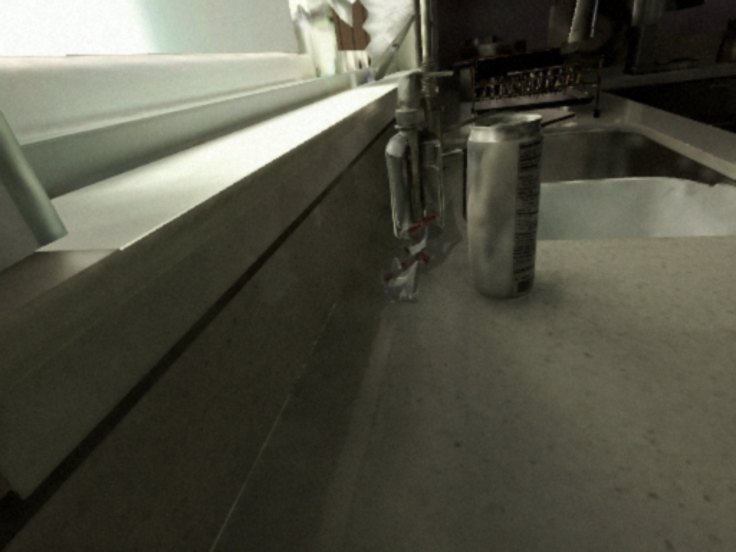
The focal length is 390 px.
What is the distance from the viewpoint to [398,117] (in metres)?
0.447

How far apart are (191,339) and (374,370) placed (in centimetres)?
15.1

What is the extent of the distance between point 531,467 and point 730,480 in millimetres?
96

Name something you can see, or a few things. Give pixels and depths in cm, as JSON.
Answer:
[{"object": "metal drink can", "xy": [499, 166], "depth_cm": 29.9}, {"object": "plastic wrapper", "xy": [429, 252], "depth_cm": 41.0}, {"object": "dish rack", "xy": [500, 69], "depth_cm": 131.7}]

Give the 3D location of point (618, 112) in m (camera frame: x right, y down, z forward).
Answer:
(0.681, -0.443, 1.048)

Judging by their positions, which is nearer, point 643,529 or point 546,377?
point 643,529

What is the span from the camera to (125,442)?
0.501 feet

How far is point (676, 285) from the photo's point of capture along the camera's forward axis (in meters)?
0.346

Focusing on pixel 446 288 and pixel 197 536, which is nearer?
pixel 197 536

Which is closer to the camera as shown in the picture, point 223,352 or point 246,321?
point 223,352

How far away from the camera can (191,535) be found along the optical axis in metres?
0.188

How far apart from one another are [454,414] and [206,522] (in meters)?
0.156

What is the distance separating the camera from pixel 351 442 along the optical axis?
248 mm

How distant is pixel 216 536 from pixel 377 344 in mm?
173

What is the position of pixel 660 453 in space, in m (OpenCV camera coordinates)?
(0.163, 0.099, 0.215)

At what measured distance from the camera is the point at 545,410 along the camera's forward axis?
0.819ft

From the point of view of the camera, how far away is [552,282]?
0.377m

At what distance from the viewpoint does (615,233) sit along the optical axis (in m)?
0.734
